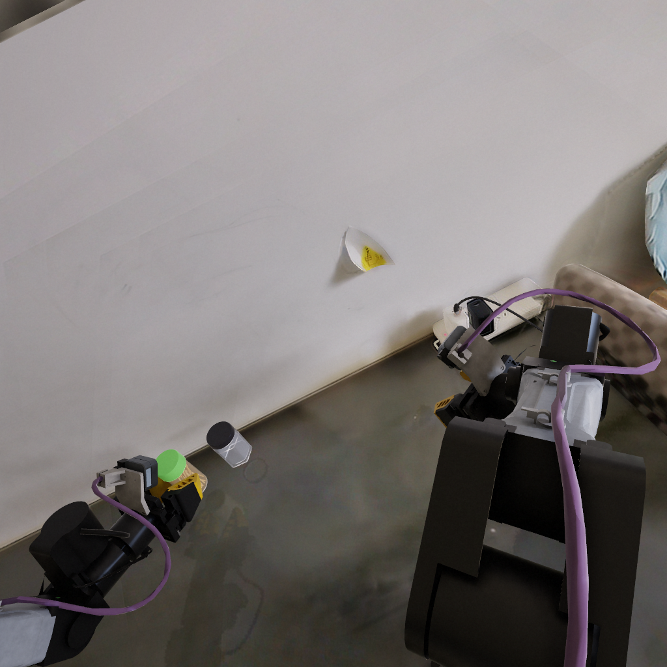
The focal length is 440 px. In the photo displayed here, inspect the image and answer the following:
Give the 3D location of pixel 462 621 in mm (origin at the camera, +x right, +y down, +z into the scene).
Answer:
(61, 135, 207)

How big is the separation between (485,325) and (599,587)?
0.331 meters

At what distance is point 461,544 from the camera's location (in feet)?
0.713

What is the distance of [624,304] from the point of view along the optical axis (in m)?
0.698

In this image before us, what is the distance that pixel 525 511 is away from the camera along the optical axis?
245mm

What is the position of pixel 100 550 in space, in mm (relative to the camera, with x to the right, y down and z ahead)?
(-299, 278, 569)

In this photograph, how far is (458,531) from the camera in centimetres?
22.0

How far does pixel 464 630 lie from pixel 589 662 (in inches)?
1.98

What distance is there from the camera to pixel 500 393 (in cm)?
52.6

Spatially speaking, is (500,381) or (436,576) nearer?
(436,576)

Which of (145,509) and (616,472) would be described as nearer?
(616,472)

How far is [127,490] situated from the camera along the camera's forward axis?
62.9 centimetres

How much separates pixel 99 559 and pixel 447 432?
561 mm

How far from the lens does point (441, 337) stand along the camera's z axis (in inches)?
32.14

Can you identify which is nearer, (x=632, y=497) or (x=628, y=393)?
(x=632, y=497)

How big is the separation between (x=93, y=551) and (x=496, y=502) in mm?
533

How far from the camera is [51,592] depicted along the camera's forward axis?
570 mm
